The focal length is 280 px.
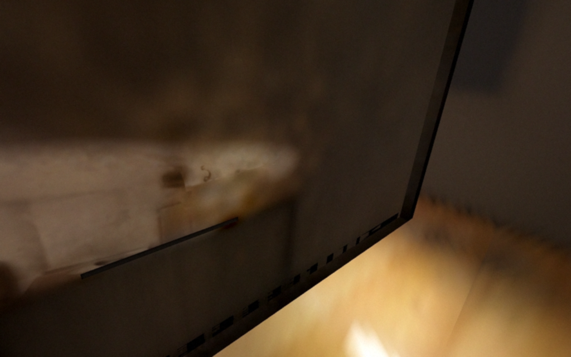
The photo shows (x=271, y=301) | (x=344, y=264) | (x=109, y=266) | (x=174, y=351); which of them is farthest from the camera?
(x=344, y=264)

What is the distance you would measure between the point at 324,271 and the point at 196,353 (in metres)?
1.039

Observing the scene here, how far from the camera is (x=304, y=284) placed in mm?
2007

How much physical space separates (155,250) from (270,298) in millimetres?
967

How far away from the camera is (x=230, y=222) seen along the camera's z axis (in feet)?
4.541

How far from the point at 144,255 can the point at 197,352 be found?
745 mm

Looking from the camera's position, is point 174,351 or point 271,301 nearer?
point 174,351

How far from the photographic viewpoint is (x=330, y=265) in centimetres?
221.0

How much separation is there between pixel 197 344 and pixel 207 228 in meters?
0.725

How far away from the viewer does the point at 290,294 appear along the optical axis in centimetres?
191.4

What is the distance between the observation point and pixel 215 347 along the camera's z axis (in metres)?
1.533

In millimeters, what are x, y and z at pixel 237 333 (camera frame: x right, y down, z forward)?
(-280, 912, 1618)

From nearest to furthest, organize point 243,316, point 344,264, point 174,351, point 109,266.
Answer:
point 109,266 < point 174,351 < point 243,316 < point 344,264

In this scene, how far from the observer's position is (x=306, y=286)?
6.524 ft

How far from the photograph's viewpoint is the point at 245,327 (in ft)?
5.450

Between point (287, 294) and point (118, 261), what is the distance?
1.177m

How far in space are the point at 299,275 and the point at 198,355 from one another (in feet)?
2.641

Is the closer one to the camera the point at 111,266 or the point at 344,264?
the point at 111,266

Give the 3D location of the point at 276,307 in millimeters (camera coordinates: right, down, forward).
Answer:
(-57, 846, 1804)

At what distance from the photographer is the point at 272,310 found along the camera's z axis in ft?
5.849

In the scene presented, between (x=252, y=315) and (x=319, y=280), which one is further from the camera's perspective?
(x=319, y=280)

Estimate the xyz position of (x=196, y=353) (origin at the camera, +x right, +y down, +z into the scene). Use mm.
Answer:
(-486, 952, 1496)

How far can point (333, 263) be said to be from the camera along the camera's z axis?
2.231m
